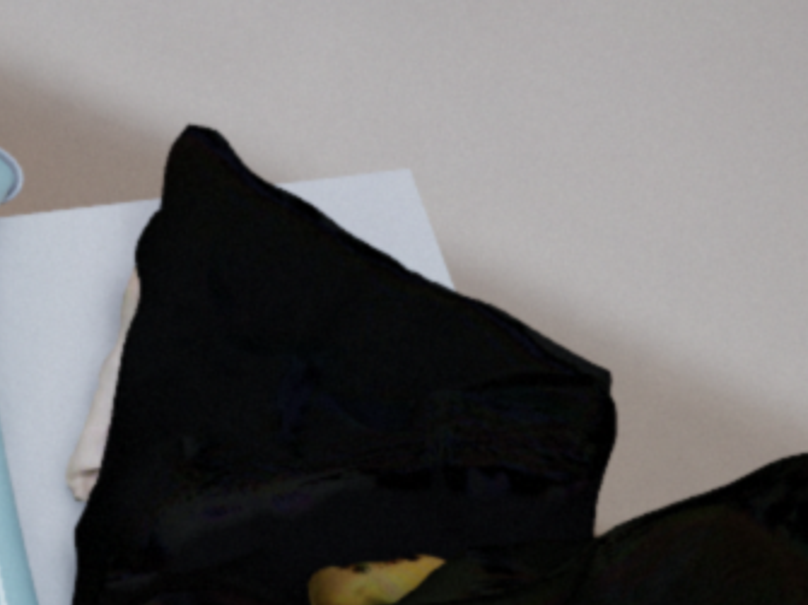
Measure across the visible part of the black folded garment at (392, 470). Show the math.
Real size ≈ 24.3 cm
Endpoints: (113, 403), (595, 520)
Size in pixels = √((595 - 113)² + (520 - 403)²) = 496 px
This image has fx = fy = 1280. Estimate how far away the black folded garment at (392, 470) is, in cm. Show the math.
Depth = focal length × real size / size in pixels = 1280 × 24.3 / 496 = 62.7 cm
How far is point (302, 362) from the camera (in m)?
0.628
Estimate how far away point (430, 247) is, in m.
0.798
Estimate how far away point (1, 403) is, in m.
0.683
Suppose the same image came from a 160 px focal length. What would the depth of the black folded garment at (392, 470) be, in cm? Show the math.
Depth = focal length × real size / size in pixels = 160 × 24.3 / 496 = 7.8 cm
